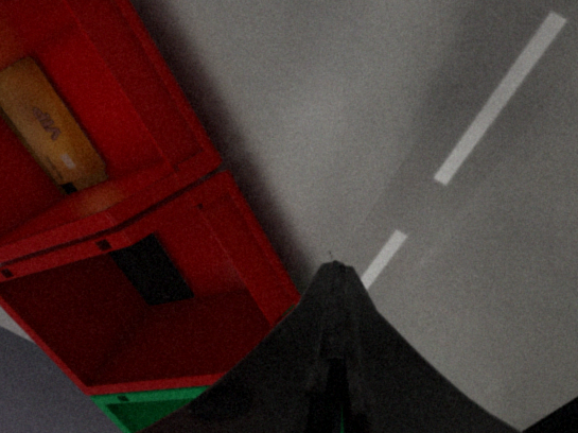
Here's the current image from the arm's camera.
<question>Along the approach direction, how far is the point at x=17, y=198 past the fingertips in m?</question>
<answer>0.109</answer>
<question>Does aligning the hand with the point at x=17, y=198 involve moving right?</question>
<answer>no</answer>
